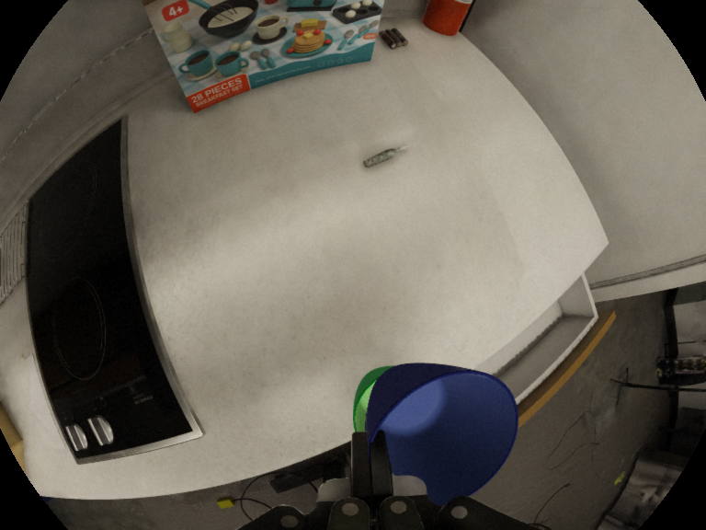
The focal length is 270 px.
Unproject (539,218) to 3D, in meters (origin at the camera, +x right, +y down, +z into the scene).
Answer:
(0.272, -0.068, 0.322)

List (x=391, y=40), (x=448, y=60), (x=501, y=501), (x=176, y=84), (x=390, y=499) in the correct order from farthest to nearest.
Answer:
(x=501, y=501) > (x=448, y=60) > (x=391, y=40) > (x=176, y=84) > (x=390, y=499)

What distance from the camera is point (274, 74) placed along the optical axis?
0.303 meters

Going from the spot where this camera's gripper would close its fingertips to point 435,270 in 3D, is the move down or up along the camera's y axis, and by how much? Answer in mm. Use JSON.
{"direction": "up", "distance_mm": 76}

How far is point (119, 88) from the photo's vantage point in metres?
0.265

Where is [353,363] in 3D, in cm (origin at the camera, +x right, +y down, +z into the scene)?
(0.0, 10.0, 26.0)

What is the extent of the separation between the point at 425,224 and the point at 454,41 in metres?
0.448

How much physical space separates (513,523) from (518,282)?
0.308 meters

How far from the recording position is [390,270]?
28.2cm

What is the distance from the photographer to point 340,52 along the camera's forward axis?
1.015 ft

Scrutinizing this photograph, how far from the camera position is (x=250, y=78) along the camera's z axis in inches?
11.47

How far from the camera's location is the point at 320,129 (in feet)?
1.013

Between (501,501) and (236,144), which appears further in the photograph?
(501,501)

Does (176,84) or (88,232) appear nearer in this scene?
(88,232)

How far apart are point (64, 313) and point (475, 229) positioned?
1.888 ft

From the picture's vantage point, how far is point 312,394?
249 millimetres

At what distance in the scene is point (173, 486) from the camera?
0.200 metres

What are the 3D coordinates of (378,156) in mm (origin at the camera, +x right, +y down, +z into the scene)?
(30, -128, 299)

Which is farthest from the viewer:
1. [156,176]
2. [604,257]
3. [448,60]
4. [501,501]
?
[501,501]

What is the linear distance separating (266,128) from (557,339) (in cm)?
62.6

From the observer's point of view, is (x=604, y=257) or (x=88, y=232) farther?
(x=604, y=257)

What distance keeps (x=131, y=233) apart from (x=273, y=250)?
19.2cm

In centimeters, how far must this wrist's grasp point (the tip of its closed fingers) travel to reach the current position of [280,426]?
17.9

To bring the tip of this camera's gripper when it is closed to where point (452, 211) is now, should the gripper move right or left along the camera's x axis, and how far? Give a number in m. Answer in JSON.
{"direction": "right", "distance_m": 0.114}

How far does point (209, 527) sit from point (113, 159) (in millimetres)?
1742

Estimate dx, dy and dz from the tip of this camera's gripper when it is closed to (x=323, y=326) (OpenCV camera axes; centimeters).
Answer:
(-3.7, -2.1, 16.0)

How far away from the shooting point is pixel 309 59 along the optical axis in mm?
302
